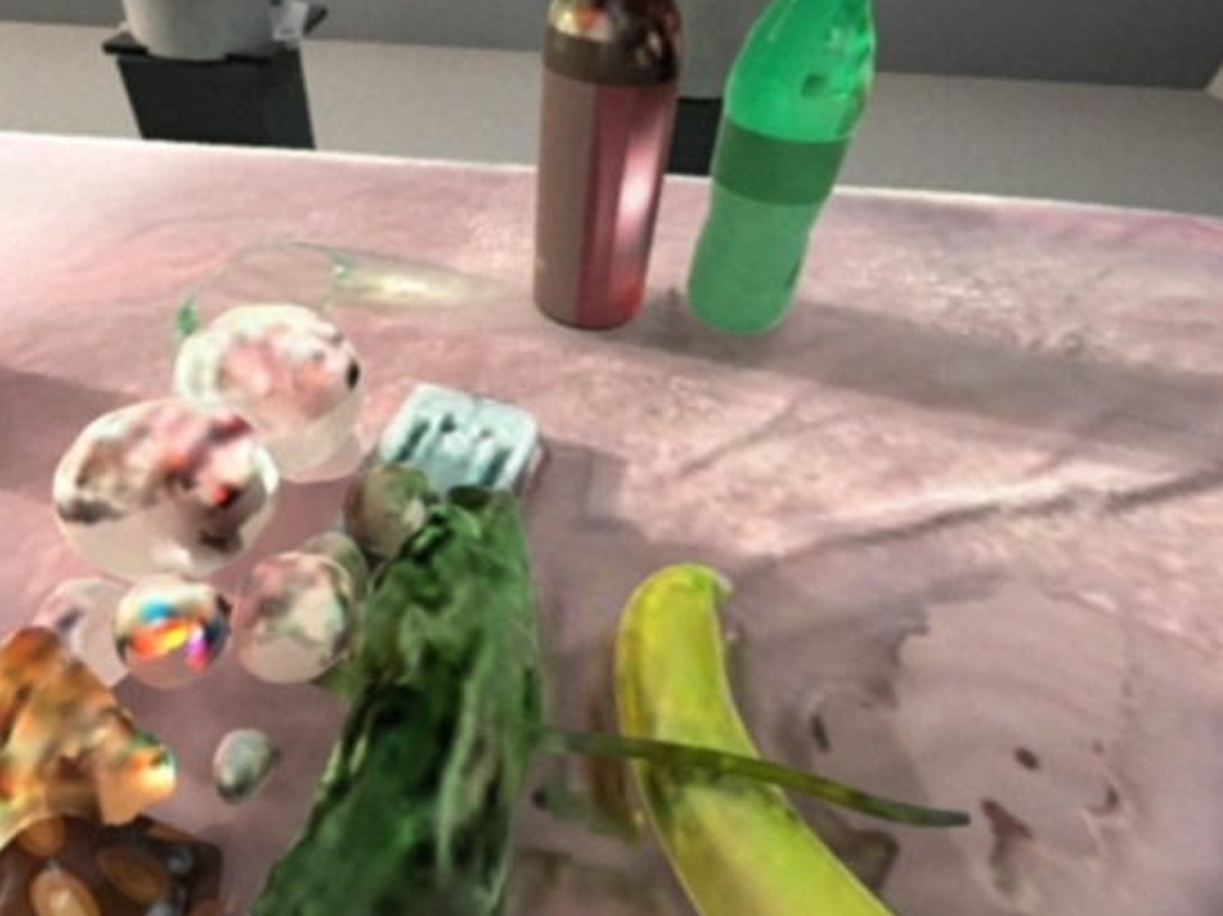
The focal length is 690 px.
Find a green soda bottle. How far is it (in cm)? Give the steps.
Position in the image: (777, 198)
Opposite edges: (740, 52), (868, 94)
Size in pixels = √((868 − 740)² + (94 − 52)²) = 135 px
Actual size ≈ 5.9 cm
Depth = focal length × actual size / size in pixels = 690 × 5.9 / 135 = 30.2 cm
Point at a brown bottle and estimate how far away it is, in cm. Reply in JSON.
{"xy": [598, 88], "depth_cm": 29.7}
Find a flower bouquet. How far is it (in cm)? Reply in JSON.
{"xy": [48, 721], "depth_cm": 17.5}
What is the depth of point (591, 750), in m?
0.19
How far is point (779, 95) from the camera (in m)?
0.30
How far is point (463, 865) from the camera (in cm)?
17.1
